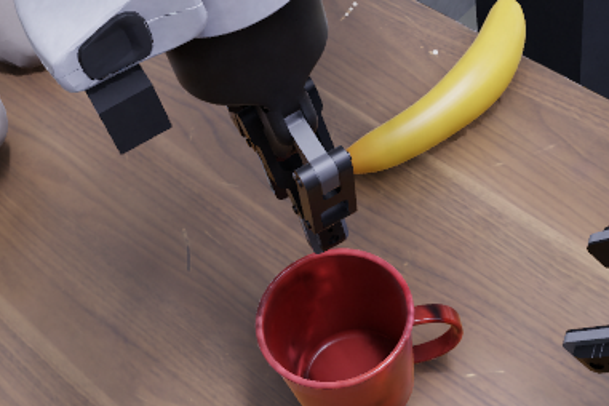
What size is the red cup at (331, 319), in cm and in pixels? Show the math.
True size ~ 10.8 cm
Opposite edges: (278, 274), (412, 388)
Size in pixels = sqrt((412 - 278)**2 + (388 - 274)**2) = 176 px
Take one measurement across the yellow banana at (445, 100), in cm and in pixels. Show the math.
True size ~ 15.0 cm
Opposite edges: (373, 172), (524, 23)
Size in pixels = sqrt((524 - 373)**2 + (172 - 23)**2) = 212 px
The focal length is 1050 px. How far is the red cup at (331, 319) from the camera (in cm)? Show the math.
Distance from the camera = focal length * true size / size in pixels = 1050 * 10.8 / 176 = 64.4 cm
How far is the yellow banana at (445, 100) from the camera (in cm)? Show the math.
Distance from the camera = focal length * true size / size in pixels = 1050 * 15.0 / 212 = 74.3 cm
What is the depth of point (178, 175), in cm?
79.2
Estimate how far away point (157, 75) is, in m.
0.85
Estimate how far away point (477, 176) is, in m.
0.73
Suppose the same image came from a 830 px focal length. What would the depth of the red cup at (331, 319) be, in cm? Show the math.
Distance from the camera = focal length * true size / size in pixels = 830 * 10.8 / 176 = 50.9 cm
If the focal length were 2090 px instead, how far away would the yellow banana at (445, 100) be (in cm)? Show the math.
Distance from the camera = focal length * true size / size in pixels = 2090 * 15.0 / 212 = 147.9 cm
